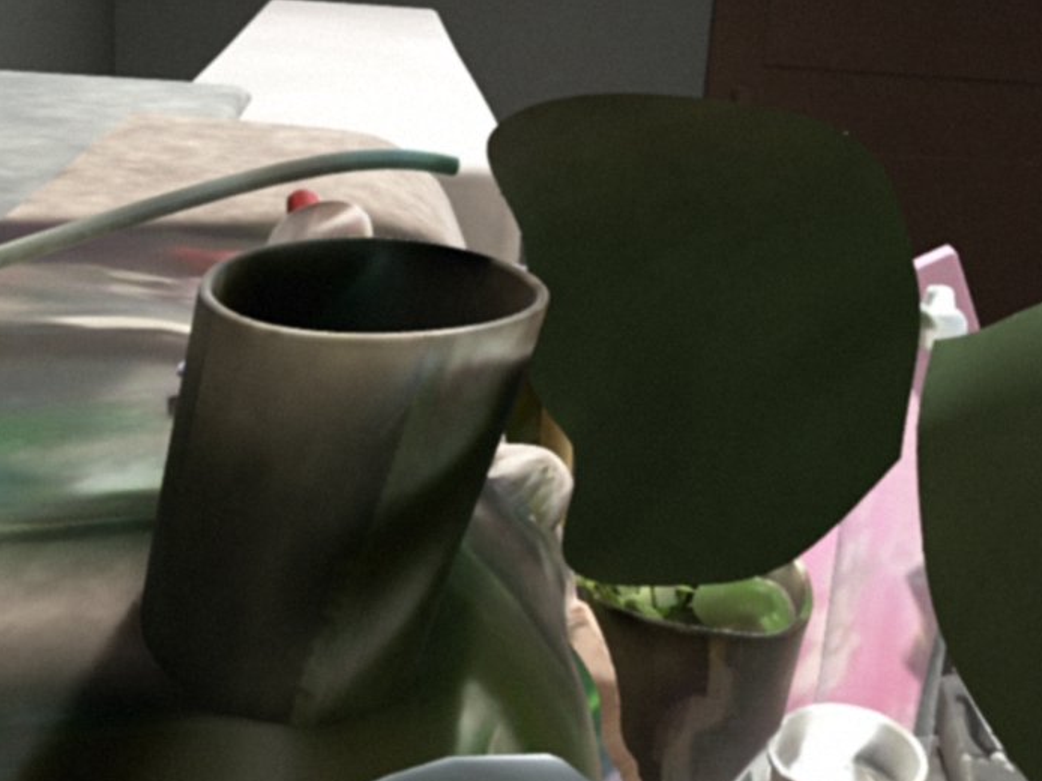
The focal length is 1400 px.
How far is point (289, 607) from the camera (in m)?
0.188
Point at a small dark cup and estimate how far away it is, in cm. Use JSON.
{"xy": [419, 385], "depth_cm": 18.5}
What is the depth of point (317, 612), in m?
0.189
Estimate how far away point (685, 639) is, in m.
0.566
